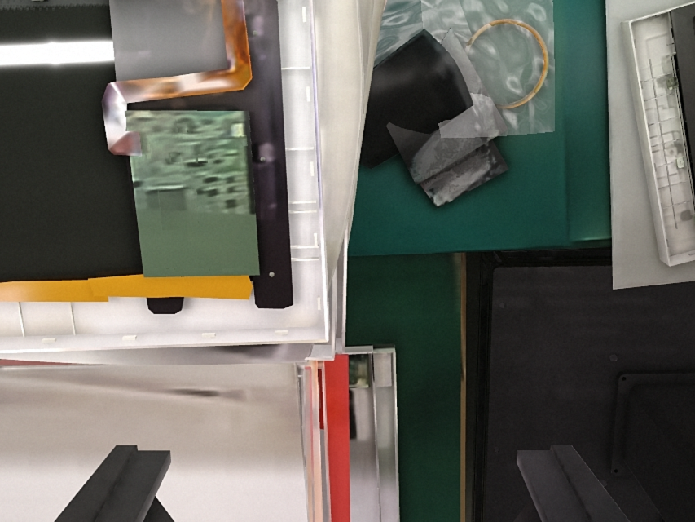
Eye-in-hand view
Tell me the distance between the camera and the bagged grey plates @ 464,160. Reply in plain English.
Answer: The bagged grey plates @ 464,160 sit 72.3 cm from the camera.
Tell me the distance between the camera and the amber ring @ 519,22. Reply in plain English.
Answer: The amber ring @ 519,22 sits 68.4 cm from the camera.
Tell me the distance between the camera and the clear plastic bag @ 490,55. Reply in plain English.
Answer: The clear plastic bag @ 490,55 sits 69.1 cm from the camera.
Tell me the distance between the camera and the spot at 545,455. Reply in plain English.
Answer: The spot at 545,455 sits 15.2 cm from the camera.
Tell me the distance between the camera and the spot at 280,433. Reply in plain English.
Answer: The spot at 280,433 sits 63.5 cm from the camera.
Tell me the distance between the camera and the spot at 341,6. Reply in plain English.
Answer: The spot at 341,6 sits 39.7 cm from the camera.
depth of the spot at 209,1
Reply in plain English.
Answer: The distance from the camera to the spot at 209,1 is 38.6 cm.
